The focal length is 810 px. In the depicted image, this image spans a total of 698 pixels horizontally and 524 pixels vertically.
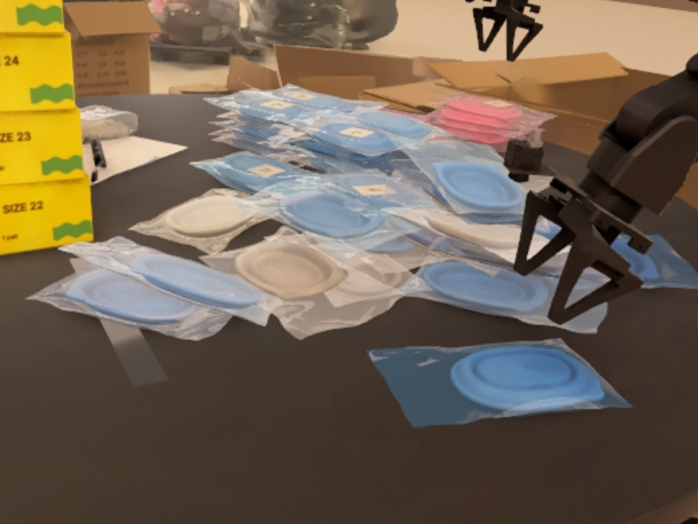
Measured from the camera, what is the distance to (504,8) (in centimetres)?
143.7

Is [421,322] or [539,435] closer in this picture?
[539,435]

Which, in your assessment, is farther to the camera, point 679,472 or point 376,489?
point 679,472

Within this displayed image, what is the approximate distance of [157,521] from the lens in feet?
1.814

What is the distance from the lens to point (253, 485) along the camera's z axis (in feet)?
1.951

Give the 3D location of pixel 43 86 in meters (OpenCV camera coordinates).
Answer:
(-0.332, -0.191, 0.875)

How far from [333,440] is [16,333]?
337 millimetres

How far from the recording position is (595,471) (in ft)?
2.105

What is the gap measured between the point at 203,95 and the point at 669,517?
4.535 ft

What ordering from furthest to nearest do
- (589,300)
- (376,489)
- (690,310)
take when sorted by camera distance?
(690,310) → (589,300) → (376,489)

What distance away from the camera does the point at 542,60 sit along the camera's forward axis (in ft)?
7.058

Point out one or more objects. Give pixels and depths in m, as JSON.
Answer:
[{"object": "bagged blue container", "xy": [471, 378], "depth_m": 0.726}, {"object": "yellow shoe box", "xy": [26, 66], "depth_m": 0.859}]

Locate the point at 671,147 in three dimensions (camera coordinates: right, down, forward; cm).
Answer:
(26.4, -9.3, 67.1)

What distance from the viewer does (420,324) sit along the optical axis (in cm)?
84.9

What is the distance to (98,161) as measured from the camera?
1.219 m

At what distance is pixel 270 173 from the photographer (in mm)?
1187

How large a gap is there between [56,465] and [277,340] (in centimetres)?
25.7

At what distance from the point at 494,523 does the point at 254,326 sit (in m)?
0.334
